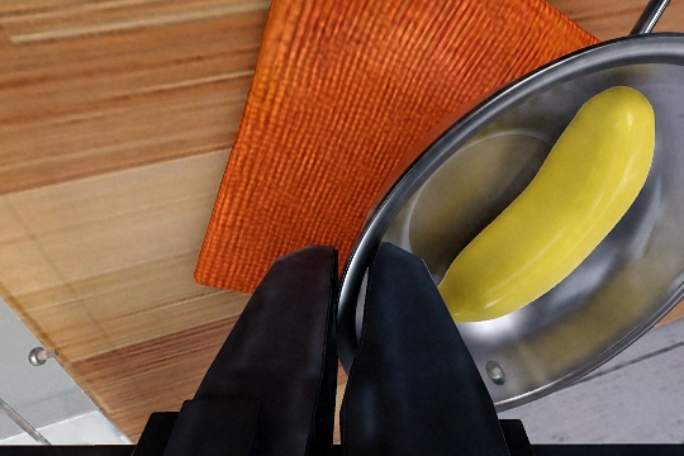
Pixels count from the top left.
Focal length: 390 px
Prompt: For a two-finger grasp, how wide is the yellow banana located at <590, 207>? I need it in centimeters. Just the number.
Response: 2.1

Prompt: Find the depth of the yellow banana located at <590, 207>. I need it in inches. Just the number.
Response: 3.3

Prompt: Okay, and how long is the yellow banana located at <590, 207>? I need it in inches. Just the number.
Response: 2.4

